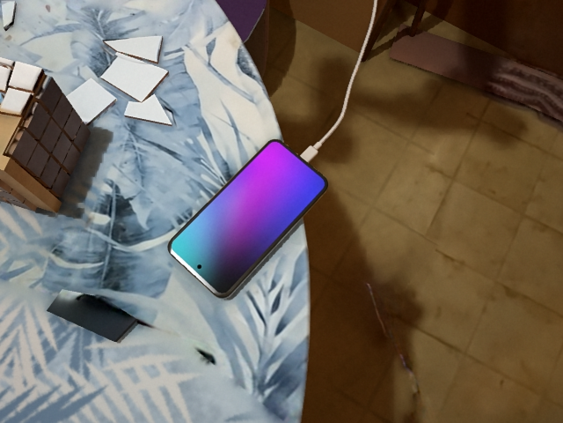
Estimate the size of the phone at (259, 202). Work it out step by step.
Physical span ~ 15.3 cm
Endpoints: (193, 275), (301, 157)
Span in the image = sqrt((301 - 193)**2 + (275 - 157)**2) = 160 px
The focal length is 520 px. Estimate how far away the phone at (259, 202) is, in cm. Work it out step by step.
Distance from the camera = focal length * physical span / span in the image = 520 * 15.3 / 160 = 49.7 cm
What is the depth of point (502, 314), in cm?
121.2
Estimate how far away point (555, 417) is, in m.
1.147
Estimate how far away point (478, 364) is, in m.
1.175
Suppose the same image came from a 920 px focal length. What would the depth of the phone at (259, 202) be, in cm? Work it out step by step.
Distance from the camera = focal length * physical span / span in the image = 920 * 15.3 / 160 = 88.0 cm
